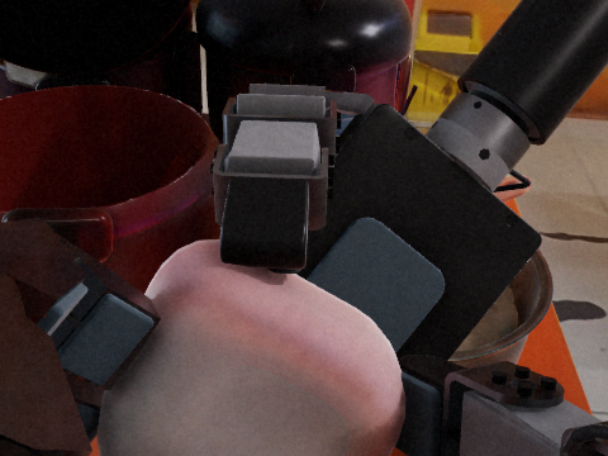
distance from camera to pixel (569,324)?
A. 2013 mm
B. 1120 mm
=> A
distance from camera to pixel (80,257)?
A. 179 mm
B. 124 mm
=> A
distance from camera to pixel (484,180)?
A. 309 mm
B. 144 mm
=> A
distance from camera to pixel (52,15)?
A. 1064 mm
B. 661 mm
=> B
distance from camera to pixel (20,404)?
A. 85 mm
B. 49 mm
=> A
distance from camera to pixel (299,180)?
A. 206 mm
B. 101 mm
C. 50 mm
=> A
